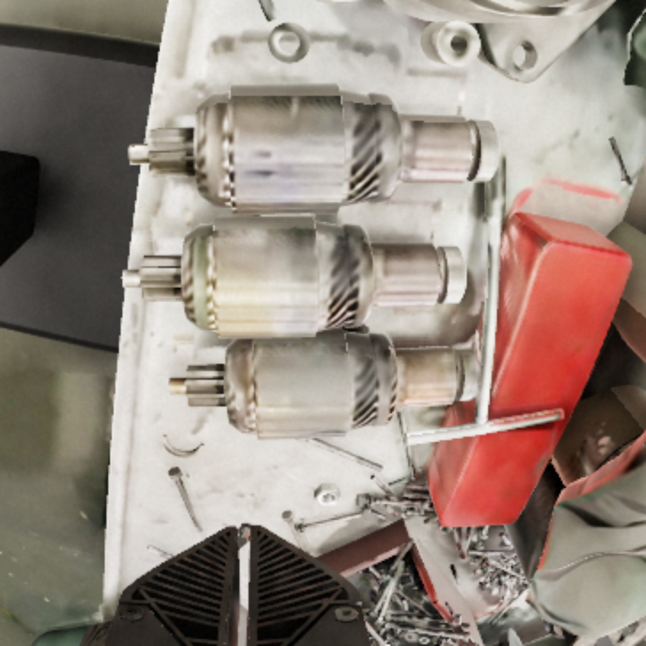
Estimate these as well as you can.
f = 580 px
Any idea how far the surface at [48, 330] is from the starter armature @ [235, 291]?

roughly 35.3 in

The starter armature @ [235, 291] vs the surface at [48, 330], which is nearer the lens?

the starter armature @ [235, 291]

Which sits closer to the camera, the surface at [565, 242] or the surface at [391, 485], in this frame?

the surface at [565, 242]

How far away does the surface at [132, 73] sit from the point where this was shot?

roughly 31.8 in

how far away is the surface at [107, 105] from the camera in this shot

roughly 32.6 in

Depth reading at the surface at [183, 487]?

roughly 14.2 in

How far from the camera would you say the surface at [47, 174] is?

roughly 34.1 in

What's the 3D distance the surface at [107, 105] to the surface at [183, 487]?

roughly 27.3 in

